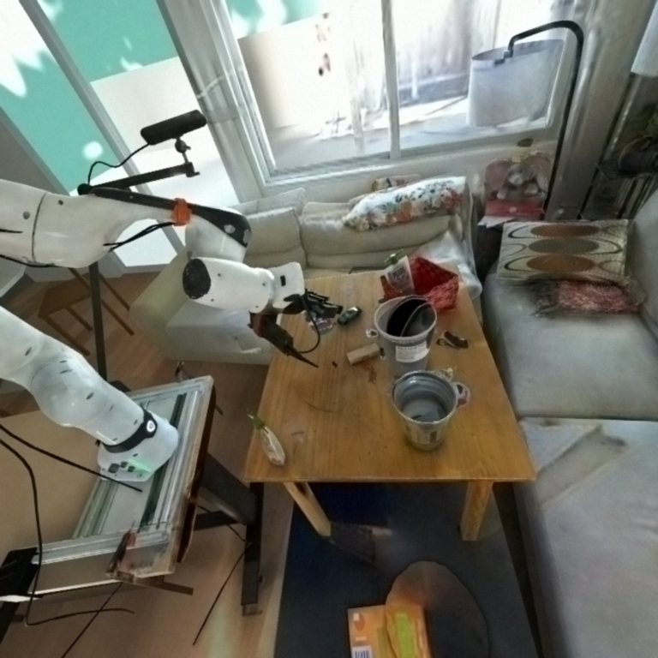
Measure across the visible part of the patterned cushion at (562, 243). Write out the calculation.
Actual size ≈ 28.0 cm
Opposite edges: (561, 281), (563, 220)
Size in pixels = √((563 − 561)² + (281 − 220)²) = 61 px
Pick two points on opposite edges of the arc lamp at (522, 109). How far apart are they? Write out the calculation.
Actual size ≈ 48.8 cm
Opposite edges: (467, 98), (568, 119)
Size in pixels = √((568 − 467)² + (119 − 98)²) = 103 px
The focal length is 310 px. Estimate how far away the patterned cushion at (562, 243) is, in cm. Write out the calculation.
Depth = focal length × actual size ÷ size in pixels = 310 × 28.0 ÷ 61 = 142.3 cm
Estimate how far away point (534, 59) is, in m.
1.246
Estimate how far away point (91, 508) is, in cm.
84.4
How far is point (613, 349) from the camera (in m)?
1.201
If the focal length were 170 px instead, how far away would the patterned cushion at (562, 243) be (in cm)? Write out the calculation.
Depth = focal length × actual size ÷ size in pixels = 170 × 28.0 ÷ 61 = 78.0 cm
